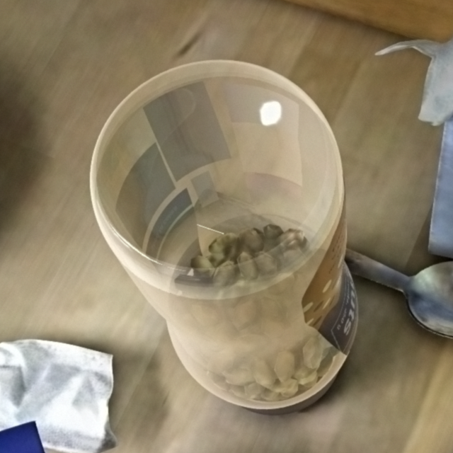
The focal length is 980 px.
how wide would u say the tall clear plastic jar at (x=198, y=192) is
7.5 cm
